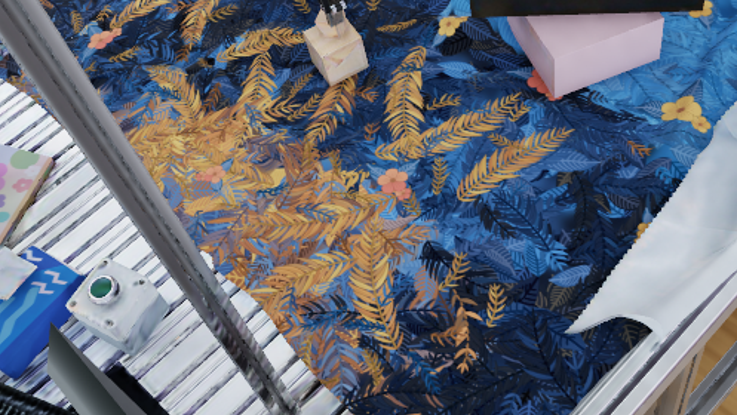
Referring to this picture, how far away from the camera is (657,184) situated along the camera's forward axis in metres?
1.008

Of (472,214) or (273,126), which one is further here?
(273,126)

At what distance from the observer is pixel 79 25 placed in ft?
4.448

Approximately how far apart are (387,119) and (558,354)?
15.06 inches

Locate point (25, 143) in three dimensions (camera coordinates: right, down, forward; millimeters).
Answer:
(-485, -91, 1237)

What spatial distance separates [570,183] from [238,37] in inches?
21.14

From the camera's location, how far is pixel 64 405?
3.310ft

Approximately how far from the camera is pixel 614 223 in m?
1.000

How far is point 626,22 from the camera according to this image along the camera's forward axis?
1065 millimetres

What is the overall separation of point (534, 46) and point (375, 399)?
48.6 centimetres

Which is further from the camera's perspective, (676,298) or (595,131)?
(595,131)

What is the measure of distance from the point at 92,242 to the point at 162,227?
0.531 meters

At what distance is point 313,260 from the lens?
1.042 m

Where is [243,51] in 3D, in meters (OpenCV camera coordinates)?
(-0.180, -0.226, 1.260)

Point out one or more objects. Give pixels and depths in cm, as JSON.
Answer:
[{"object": "pink box", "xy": [617, 37], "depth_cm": 106.1}, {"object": "button box", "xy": [119, 320], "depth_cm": 96.6}, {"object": "tissue pack", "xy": [21, 311], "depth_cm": 102.5}]

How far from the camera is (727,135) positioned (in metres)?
1.036

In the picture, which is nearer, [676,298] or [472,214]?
[676,298]

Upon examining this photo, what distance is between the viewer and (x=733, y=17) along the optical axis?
113.2 cm
